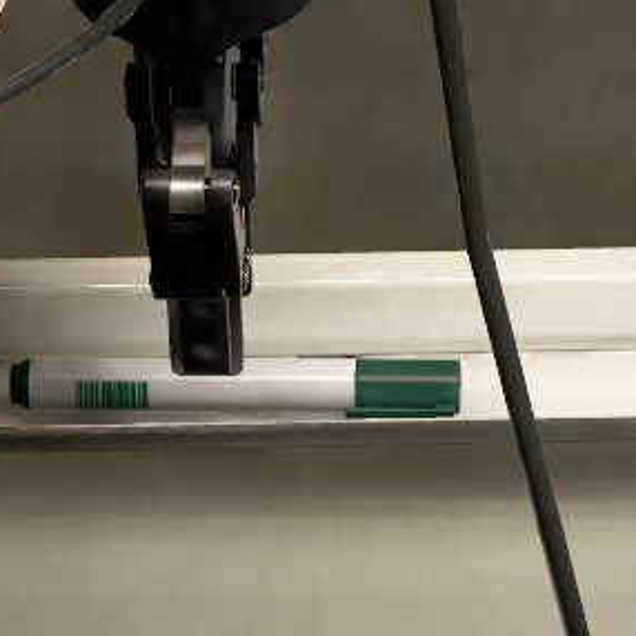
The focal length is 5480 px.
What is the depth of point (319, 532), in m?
2.15
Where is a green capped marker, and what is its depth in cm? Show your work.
Position in the image: (296, 385)
Opposite edges: (8, 385), (353, 385)
Size in pixels = 353 − 8 = 345 px
Physical size ≈ 11.0 cm
Distance from the camera = focal length × physical size ÷ size in pixels = 5480 × 11.0 ÷ 345 = 174.7 cm
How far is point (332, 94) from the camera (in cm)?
207.4
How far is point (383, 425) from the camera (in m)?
1.72
